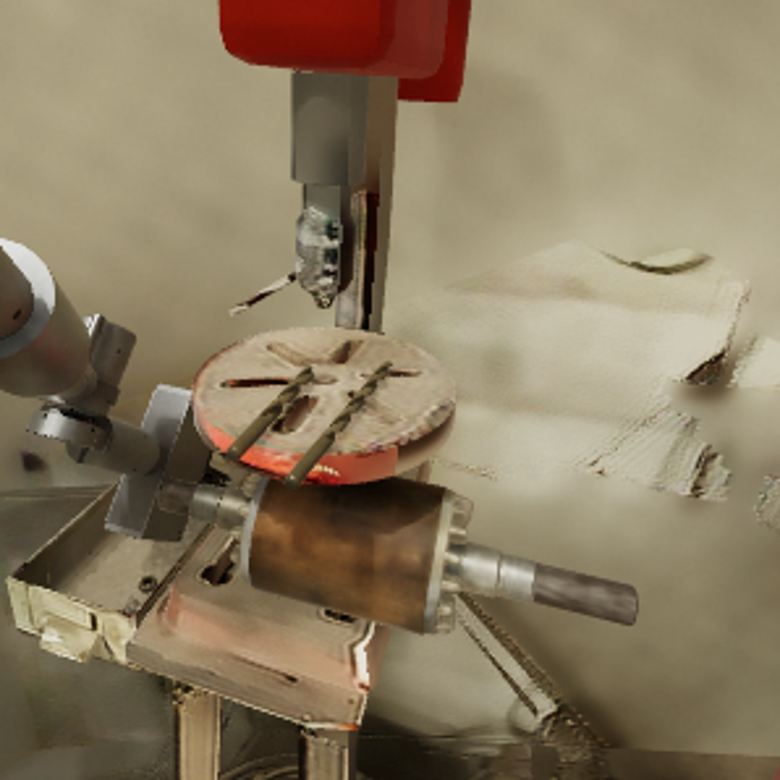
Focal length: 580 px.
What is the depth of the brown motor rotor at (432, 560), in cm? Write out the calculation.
True size ≈ 37.2 cm
Opposite edges: (160, 486), (635, 616)
Apparent size = sqrt((635 - 160)^2 + (616 - 486)^2) = 492 px
Depth = focal length * true size / apparent size = 580 * 37.2 / 492 = 43.9 cm
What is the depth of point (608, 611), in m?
0.401
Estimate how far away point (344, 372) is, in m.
0.458
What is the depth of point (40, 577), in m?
0.551
